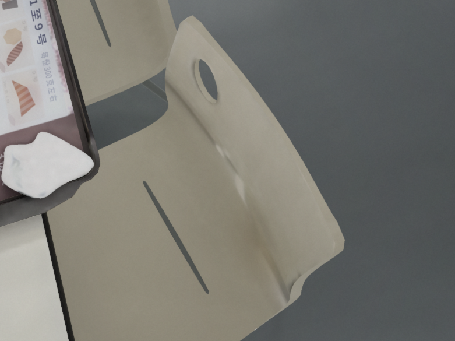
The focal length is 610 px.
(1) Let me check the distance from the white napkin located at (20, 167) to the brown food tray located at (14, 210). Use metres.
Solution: 0.057 meters
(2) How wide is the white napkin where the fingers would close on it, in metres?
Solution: 0.105 meters
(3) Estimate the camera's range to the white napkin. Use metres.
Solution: 0.805 meters
